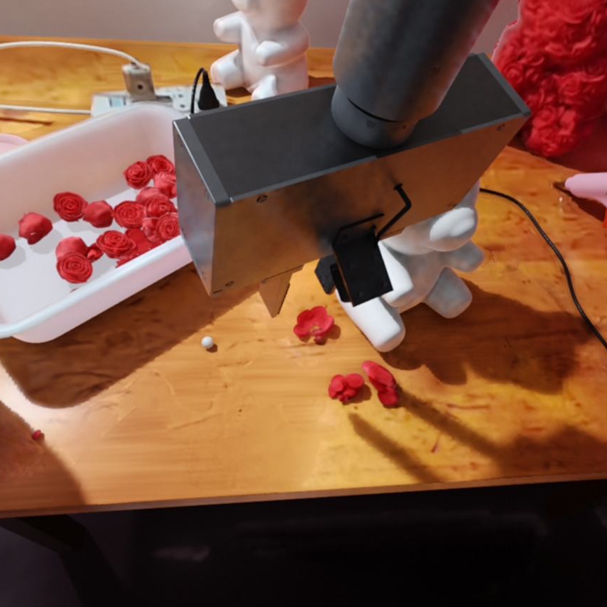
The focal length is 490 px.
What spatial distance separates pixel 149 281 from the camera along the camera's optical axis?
49.7 centimetres

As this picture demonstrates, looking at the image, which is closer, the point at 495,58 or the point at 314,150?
the point at 314,150

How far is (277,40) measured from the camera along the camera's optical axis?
2.006 feet

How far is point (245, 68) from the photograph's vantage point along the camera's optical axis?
2.191 feet

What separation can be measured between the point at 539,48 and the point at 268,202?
565 millimetres

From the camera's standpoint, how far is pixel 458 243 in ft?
1.247

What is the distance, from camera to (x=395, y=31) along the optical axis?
154 mm

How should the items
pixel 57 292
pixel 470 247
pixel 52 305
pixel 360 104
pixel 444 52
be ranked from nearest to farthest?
pixel 444 52, pixel 360 104, pixel 52 305, pixel 470 247, pixel 57 292

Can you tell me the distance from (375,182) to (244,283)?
3.33 inches

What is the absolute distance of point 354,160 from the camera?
201mm

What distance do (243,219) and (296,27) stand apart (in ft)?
1.776

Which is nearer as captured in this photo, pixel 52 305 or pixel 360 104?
pixel 360 104

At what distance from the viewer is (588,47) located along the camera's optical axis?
55.1 cm

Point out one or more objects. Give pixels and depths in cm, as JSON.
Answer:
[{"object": "black power cord", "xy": [577, 305], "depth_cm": 52.6}, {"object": "white cable", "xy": [85, 47], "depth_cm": 58.3}, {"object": "red rose", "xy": [99, 212], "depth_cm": 52.8}, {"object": "long red petal", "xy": [376, 375], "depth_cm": 46.3}]

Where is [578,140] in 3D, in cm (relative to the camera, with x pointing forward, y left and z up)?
(62.7, -35.6, 21.2)

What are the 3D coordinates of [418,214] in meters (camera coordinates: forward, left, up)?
(0.286, -0.068, 0.052)

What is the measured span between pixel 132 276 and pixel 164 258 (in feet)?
0.112

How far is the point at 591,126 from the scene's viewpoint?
24.72 inches
